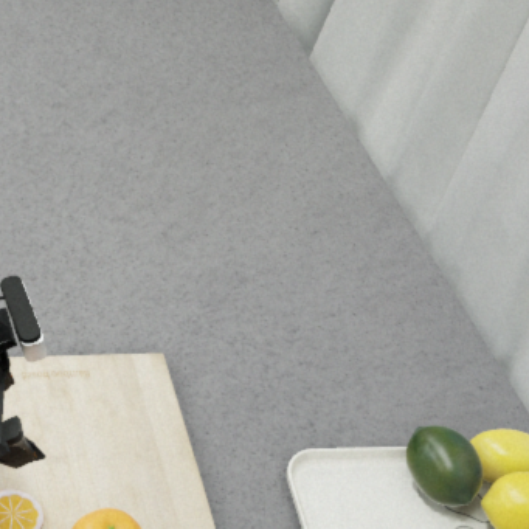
check: width of the dark green fruit near [456, 480] < 0.05m? -> No
